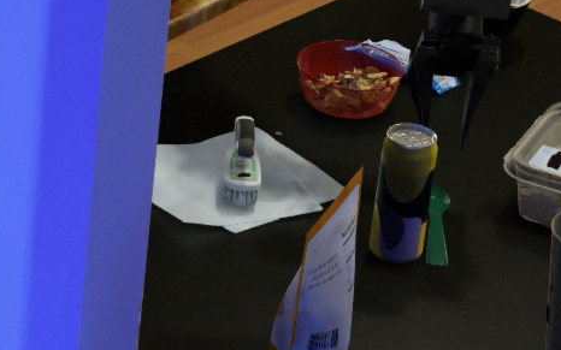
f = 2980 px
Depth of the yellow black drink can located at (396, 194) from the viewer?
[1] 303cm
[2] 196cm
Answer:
1
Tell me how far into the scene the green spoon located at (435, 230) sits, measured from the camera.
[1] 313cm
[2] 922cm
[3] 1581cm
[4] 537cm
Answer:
1
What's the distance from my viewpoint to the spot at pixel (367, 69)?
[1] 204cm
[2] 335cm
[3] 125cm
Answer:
2
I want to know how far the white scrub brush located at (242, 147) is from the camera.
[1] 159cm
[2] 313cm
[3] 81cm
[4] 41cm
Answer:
2
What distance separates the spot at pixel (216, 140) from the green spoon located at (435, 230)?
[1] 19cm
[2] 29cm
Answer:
2
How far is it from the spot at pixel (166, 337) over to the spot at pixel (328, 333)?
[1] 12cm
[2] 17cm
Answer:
2
